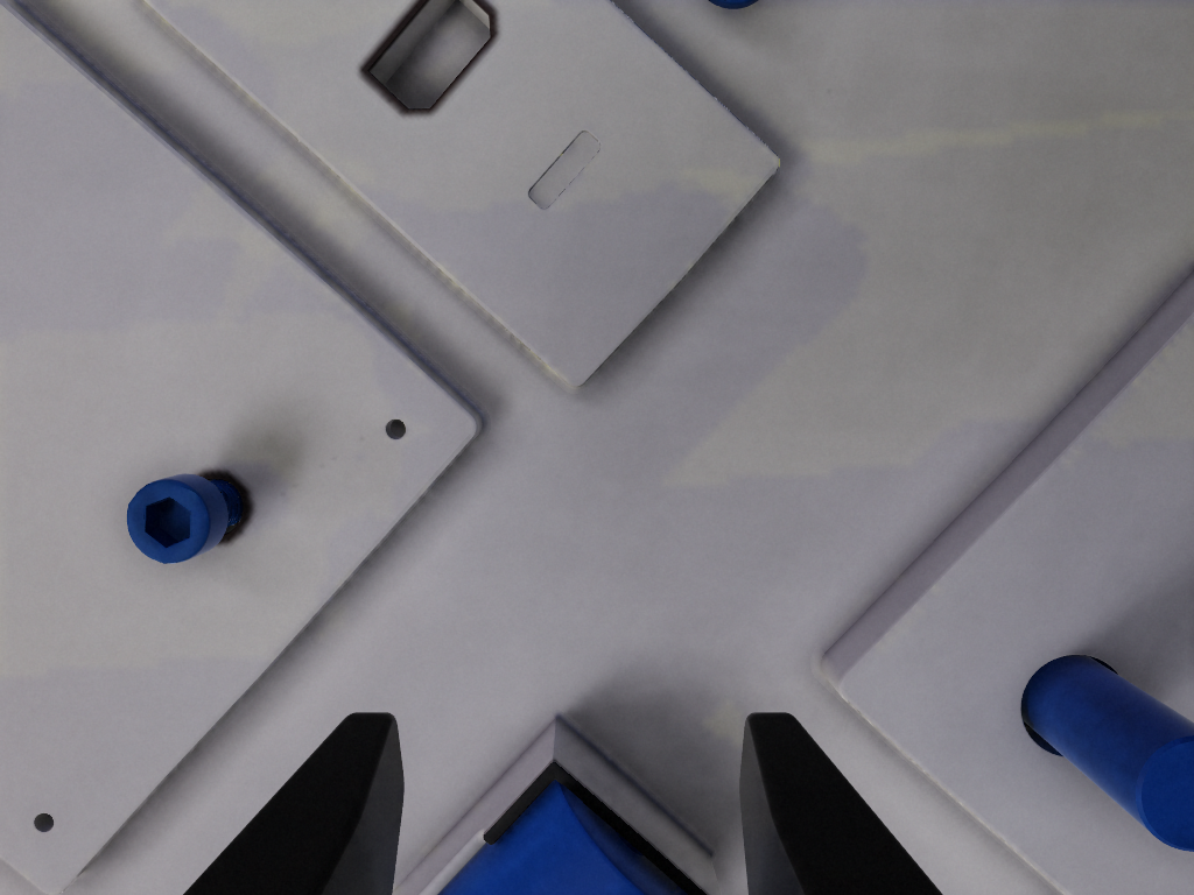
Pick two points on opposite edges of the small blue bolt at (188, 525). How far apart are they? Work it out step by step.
Actual size: about 1.2 cm
Endpoints: (172, 476), (198, 555)
Size in pixels = sqrt((198 - 172)^2 + (555 - 476)^2) = 83 px
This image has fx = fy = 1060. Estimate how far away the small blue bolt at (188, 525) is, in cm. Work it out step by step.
Depth = focal length * actual size / size in pixels = 1060 * 1.2 / 83 = 15.3 cm
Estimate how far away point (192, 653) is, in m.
0.178
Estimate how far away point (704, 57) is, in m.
0.178
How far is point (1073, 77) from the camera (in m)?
0.178
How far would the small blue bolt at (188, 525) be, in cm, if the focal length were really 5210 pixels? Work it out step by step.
Depth = focal length * actual size / size in pixels = 5210 * 1.2 / 83 = 75.3 cm
